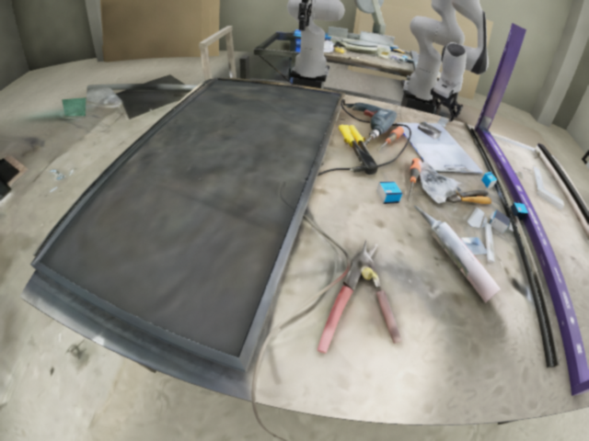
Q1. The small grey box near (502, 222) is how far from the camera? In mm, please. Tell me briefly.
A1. About 690 mm.

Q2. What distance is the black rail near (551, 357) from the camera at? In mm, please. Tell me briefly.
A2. Close to 448 mm.

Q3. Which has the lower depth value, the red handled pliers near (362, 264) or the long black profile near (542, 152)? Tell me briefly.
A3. Looks like the red handled pliers.

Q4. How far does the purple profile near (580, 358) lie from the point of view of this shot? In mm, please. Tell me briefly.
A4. Depth: 409 mm.

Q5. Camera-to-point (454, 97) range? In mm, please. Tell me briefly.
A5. 958 mm.

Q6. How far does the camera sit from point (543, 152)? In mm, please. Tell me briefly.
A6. Roughly 1006 mm from the viewpoint.

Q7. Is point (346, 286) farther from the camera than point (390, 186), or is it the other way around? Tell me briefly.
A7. It would be point (390, 186).

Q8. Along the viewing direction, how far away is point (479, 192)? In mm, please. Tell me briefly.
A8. Maybe 799 mm.

